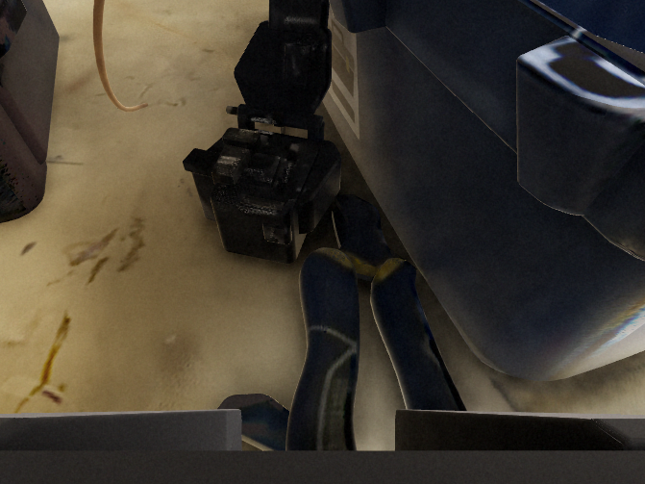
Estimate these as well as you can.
farther from camera: the tan orange cord at (100, 61) than point (285, 170)? Yes or no? no
Determine whether point (642, 62) is positioned farther from the camera than point (371, 98). Yes or no? no
Of point (335, 433) and point (234, 142), which one is farther from the camera? Answer in a sentence. Between point (234, 142) and point (335, 433), the more distant from the lens is point (234, 142).
Point (335, 433) to the tan orange cord at (100, 61), how far? Answer in a sentence. The distance separating point (335, 433) and the tan orange cord at (100, 61) is roughly 146 millimetres.
Tell me if point (530, 28) is nearer to the camera than 40 millimetres. Yes or no? no
